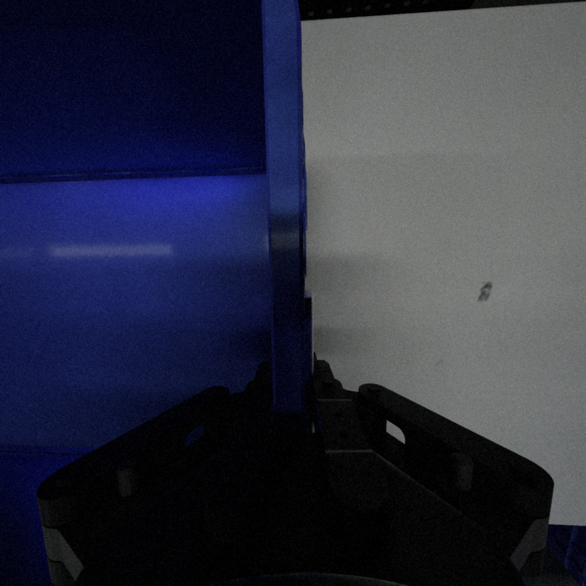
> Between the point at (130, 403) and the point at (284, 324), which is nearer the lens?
The point at (284, 324) is closest.
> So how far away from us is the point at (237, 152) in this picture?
The point at (237, 152) sits about 19.6 cm away.
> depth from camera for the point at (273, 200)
I'd say 7.5 cm.
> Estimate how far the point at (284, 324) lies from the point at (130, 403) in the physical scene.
About 28.4 cm, straight-line.
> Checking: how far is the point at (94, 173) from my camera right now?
It's 23.5 cm away.
